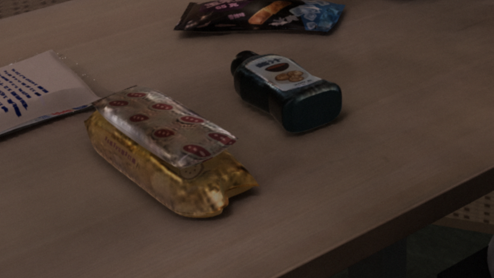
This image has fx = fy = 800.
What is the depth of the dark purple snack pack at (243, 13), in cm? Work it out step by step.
Physical size: about 20.3 cm
Edge pixels: (183, 14), (341, 12)
Apparent size = sqrt((341 - 183)^2 + (14 - 12)^2) = 158 px
Distance = focal length * physical size / apparent size = 800 * 20.3 / 158 = 102.8 cm
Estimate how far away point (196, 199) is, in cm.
62.5
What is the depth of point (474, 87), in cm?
80.4
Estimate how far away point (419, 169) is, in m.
0.673
